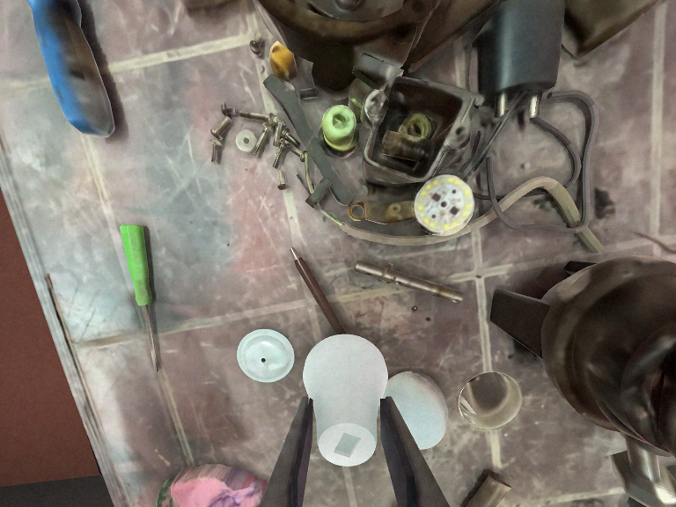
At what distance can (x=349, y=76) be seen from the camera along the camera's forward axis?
0.445ft

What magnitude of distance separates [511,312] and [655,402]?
0.07 meters

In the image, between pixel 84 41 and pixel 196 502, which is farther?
pixel 196 502

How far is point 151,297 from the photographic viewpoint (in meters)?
0.17

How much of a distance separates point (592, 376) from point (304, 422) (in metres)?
0.15

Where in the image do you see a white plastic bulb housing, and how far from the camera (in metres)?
(345, 415), 0.095 metres

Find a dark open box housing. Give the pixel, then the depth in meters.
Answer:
[430, 110], 0.118 meters

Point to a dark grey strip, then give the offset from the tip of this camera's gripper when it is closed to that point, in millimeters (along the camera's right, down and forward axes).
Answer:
[275, 82], offset (-51, -217, 34)

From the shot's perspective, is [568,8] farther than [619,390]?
Yes

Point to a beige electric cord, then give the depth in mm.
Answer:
[404, 241], 154 mm

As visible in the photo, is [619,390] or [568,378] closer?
[619,390]

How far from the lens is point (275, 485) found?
6.4 cm

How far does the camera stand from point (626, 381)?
0.294 feet

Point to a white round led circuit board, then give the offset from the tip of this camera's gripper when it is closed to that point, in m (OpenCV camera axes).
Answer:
(432, 202), offset (0.063, -0.129, 0.031)

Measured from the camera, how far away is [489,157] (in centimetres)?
14.7

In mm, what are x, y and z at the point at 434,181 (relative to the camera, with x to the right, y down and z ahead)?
(68, -51, 138)

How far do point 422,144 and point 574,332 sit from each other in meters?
0.14

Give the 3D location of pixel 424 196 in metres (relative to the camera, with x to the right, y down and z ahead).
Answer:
(0.062, -0.041, 0.140)

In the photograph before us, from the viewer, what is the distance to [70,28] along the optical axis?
0.422 ft

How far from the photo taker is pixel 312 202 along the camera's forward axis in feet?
0.48

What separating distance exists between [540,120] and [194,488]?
420 mm

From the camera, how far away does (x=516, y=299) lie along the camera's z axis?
14.5 cm
